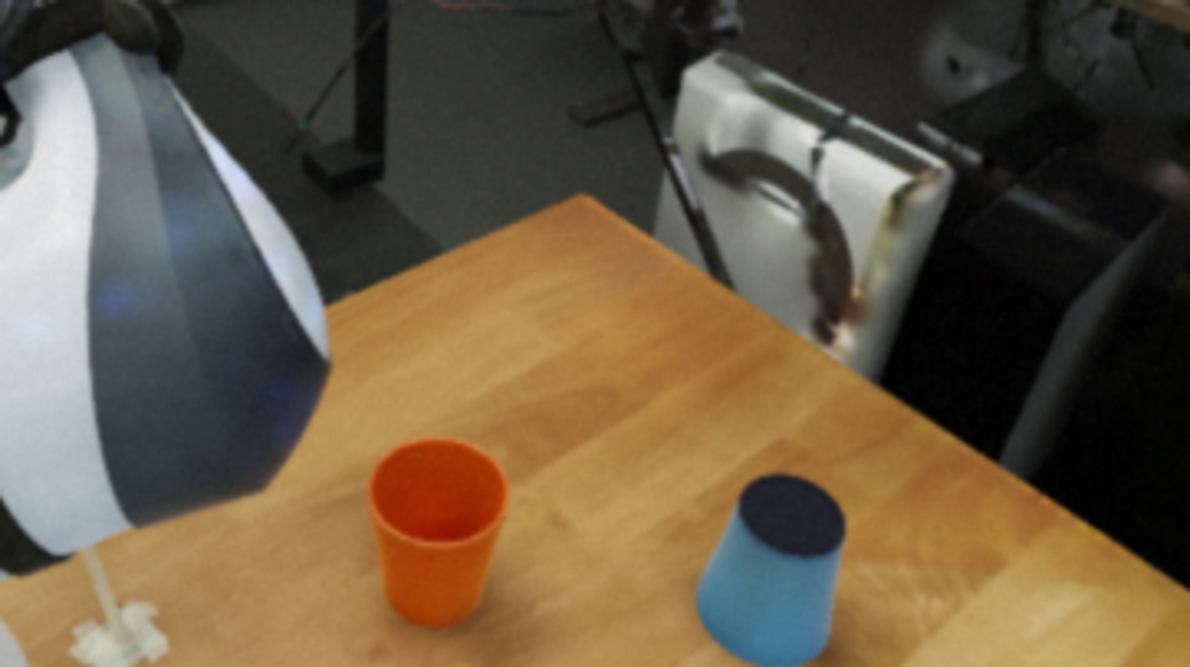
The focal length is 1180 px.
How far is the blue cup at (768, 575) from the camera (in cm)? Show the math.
Physical size: about 10.6 cm
Endpoints: (755, 663), (784, 473)
Size in the image = sqrt((784 - 755)^2 + (663 - 473)^2) = 192 px
Depth = focal length * physical size / size in the image = 1180 * 10.6 / 192 = 65.1 cm
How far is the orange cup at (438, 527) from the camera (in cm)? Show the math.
Physical size: about 10.4 cm
Endpoints: (438, 437), (438, 627)
Size in the image = 627 - 437 = 190 px
Depth = focal length * physical size / size in the image = 1180 * 10.4 / 190 = 64.6 cm
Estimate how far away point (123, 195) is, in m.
0.280
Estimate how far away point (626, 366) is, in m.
0.857
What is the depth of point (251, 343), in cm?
28.0
